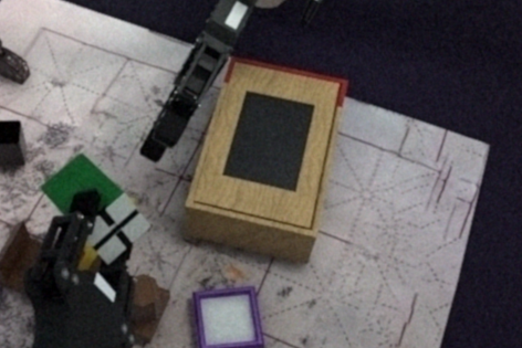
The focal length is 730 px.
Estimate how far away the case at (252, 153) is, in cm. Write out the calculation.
True size: about 10.4 cm
Edges: (204, 142), (329, 173)
Size in the image = sqrt((329 - 204)^2 + (173 - 142)^2) = 129 px
Depth = focal length * true size / size in the image = 730 * 10.4 / 129 = 58.9 cm
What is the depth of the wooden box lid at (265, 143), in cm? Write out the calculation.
True size: about 9.2 cm
Edges: (213, 133), (324, 156)
Size in the image = sqrt((324 - 213)^2 + (156 - 133)^2) = 113 px
Depth = focal length * true size / size in the image = 730 * 9.2 / 113 = 59.4 cm
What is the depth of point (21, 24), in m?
0.740
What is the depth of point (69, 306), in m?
0.409
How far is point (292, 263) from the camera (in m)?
0.603
